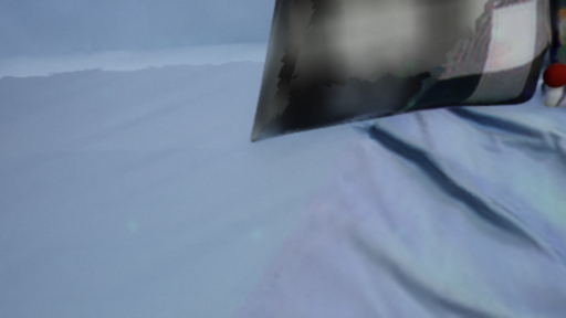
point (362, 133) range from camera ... 58.0cm.
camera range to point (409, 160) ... 54.0cm.
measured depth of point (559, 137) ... 54.6cm.
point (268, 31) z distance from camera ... 68.3cm.
